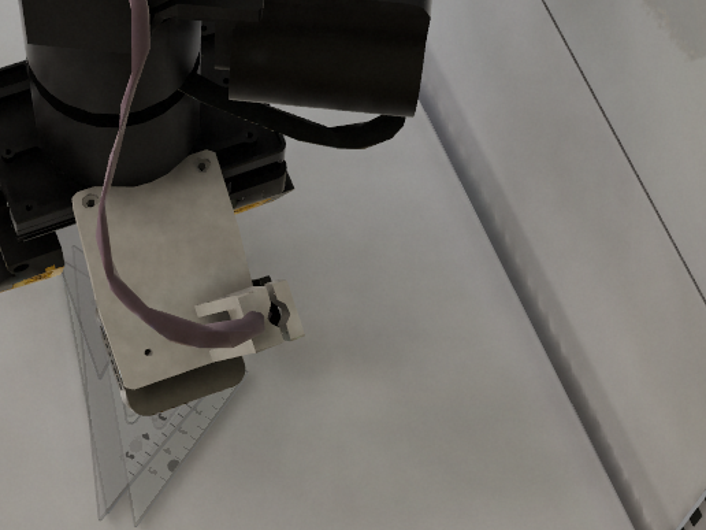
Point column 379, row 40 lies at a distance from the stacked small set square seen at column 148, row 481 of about 0.249 meters.
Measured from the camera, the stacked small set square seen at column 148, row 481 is 0.809 meters away.
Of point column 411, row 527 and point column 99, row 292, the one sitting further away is point column 411, row 527.
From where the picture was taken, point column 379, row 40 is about 0.630 meters away.
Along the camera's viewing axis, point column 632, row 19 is 0.664 meters out.
